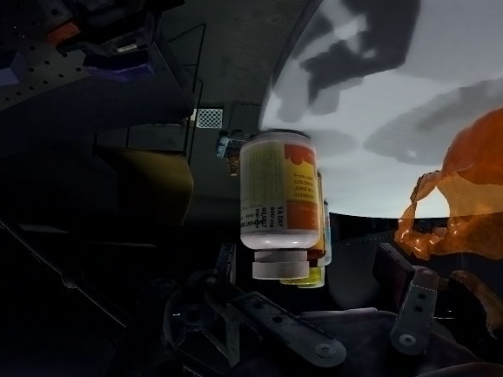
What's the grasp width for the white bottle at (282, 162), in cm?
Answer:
About 5.3 centimetres, judging by the image.
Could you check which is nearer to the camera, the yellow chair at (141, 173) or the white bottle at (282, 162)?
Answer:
It looks like the white bottle is nearer.
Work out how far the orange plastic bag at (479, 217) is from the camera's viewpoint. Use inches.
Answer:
Depth: 8.8 inches.
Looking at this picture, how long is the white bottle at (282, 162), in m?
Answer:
Roughly 0.077 metres.
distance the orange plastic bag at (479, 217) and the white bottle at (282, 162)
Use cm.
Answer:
About 22.6 centimetres apart.
